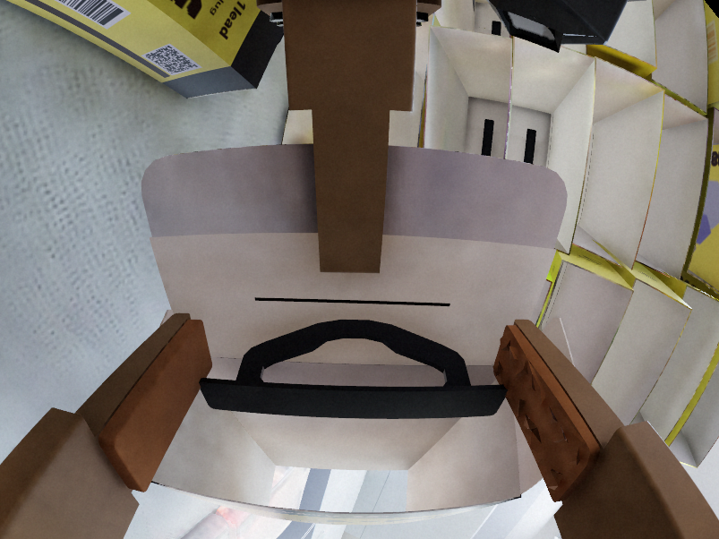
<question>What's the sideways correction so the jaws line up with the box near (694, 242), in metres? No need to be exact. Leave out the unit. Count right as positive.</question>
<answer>0.21</answer>
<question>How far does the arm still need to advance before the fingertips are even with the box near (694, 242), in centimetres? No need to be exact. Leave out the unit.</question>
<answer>8</answer>
